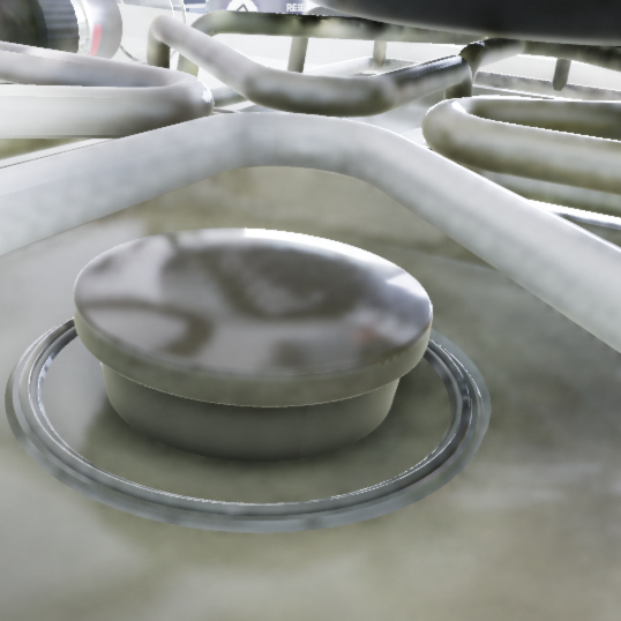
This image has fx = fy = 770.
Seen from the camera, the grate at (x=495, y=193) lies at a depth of 8.3 cm.
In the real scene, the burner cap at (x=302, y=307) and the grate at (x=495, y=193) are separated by 5.0 cm, point to point.
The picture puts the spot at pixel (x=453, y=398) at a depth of 14.5 cm.
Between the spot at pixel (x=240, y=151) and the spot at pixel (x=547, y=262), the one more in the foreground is the spot at pixel (x=547, y=262).
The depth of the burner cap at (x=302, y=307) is 12.7 cm.
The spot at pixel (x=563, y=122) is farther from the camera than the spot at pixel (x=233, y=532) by 3.9 cm.
